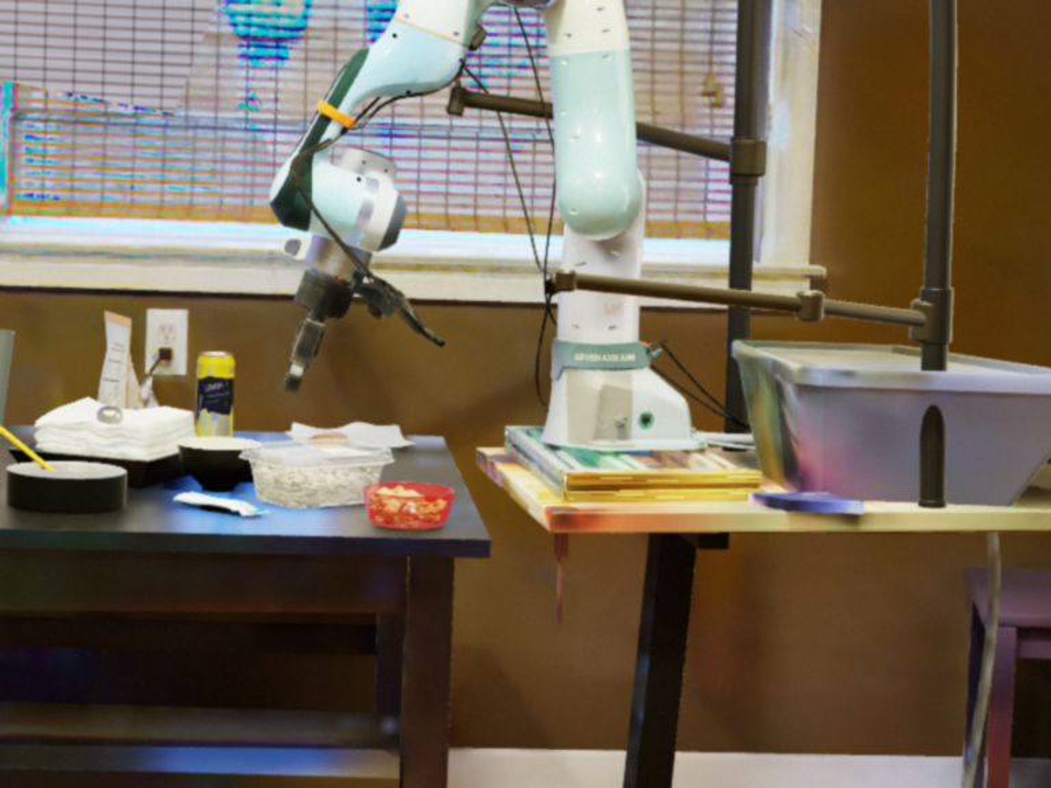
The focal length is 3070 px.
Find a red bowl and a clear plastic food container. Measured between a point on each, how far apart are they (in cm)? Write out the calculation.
Red bowl: at (412, 506), depth ≈ 390.6 cm
Clear plastic food container: at (296, 471), depth ≈ 403.4 cm
Gap across the image ≈ 16.3 cm
Depth gap = 403.4 - 390.6 = 12.8 cm
Distance = √(gap across the image² + depth gap²) = √(16.3² + 12.8²) = 20.7 cm
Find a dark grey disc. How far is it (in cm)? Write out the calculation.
Location: (67, 478)
Edge pixels: (7, 487), (125, 487)
Span in pixels = 125 - 7 = 118 px
True span ≈ 15.2 cm
Depth = focal length × true span / span in pixels = 3070 × 15.2 / 118 = 395.5 cm
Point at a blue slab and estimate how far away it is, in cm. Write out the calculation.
Location: (838, 502)
Edge pixels: (748, 499), (864, 504)
Span in pixels = √((864 - 748)² + (504 - 499)²) = 116 px
True span ≈ 15.4 cm
Depth = focal length × true span / span in pixels = 3070 × 15.4 / 116 = 407.6 cm
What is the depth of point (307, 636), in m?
4.97
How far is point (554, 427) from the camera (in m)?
4.13
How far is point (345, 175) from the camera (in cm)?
411.6
